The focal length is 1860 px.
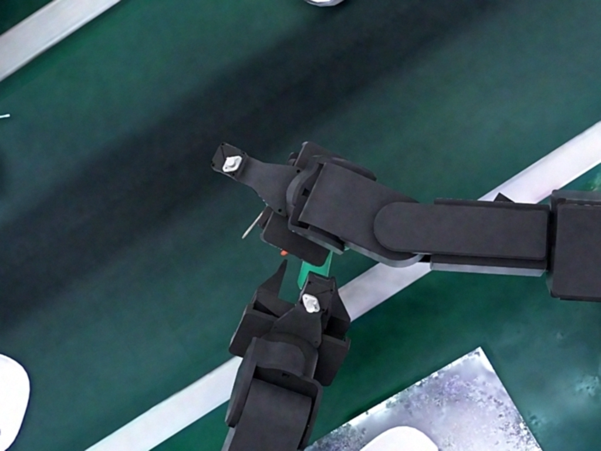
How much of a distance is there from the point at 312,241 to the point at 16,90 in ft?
1.706

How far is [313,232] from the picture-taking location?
162.7cm

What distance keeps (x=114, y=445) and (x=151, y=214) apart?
250 millimetres

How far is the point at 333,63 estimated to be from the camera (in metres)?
1.984

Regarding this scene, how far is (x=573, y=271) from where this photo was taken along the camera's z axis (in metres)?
1.569

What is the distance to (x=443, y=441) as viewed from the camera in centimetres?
191.1

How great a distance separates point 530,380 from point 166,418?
0.384 metres

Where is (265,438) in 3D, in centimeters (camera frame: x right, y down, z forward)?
(-3.1, 18.9, 164.8)

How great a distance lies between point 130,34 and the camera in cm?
202.3

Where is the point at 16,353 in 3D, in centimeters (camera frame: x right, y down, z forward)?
(-30.8, 13.9, 201.5)

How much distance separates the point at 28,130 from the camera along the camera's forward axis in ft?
6.669

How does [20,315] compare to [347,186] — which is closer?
[347,186]

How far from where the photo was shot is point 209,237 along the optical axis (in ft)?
6.532

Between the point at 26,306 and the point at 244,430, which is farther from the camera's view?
the point at 26,306

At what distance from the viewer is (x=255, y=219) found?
1985 millimetres

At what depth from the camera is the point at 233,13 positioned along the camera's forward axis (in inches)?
78.97

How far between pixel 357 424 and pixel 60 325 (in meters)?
0.343

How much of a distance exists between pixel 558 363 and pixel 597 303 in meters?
0.072

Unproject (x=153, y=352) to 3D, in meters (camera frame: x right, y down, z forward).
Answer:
(-0.157, 0.135, 1.991)

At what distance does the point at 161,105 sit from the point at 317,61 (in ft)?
0.581

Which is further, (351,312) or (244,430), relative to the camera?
(351,312)
